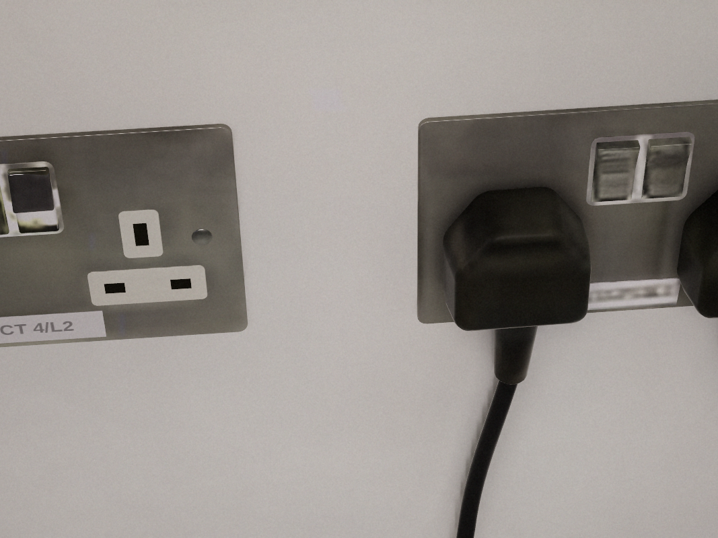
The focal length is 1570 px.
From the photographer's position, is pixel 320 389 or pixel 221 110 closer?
pixel 221 110

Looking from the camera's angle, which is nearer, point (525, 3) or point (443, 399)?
point (525, 3)

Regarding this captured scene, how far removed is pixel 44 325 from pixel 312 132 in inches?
4.67

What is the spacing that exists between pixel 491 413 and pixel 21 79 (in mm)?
203

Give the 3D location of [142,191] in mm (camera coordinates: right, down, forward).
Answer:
(-69, -25, 503)

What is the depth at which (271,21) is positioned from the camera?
0.469 m

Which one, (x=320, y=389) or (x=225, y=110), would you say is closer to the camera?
(x=225, y=110)

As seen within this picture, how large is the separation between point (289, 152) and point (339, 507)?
0.171 m

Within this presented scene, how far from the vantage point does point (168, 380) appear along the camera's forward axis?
0.560 metres

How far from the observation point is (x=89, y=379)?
1.825ft

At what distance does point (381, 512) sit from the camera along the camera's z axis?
2.013 feet

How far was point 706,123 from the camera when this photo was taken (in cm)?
50.3

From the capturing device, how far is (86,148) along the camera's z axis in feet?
1.608

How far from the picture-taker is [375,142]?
0.500 metres

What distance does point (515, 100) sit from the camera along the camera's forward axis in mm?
494

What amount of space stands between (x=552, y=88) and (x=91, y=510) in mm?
246

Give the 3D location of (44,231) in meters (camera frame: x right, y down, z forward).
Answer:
(-0.102, -0.012, 0.507)
